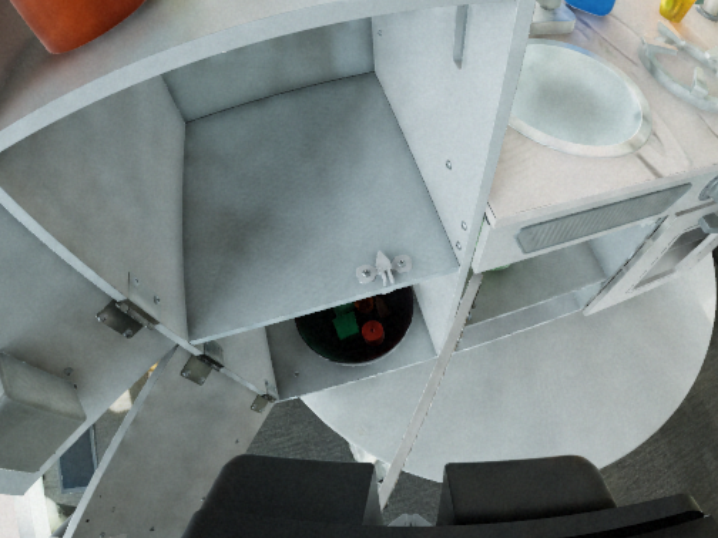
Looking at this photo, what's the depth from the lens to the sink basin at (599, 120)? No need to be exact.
Somewhere near 35 cm.
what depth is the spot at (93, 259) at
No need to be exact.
The depth is 22 cm.
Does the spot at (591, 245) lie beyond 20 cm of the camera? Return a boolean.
True
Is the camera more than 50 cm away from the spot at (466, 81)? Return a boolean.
False
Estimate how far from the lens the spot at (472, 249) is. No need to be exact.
Depth: 32 cm.
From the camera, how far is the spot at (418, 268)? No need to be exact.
Somewhere near 34 cm.
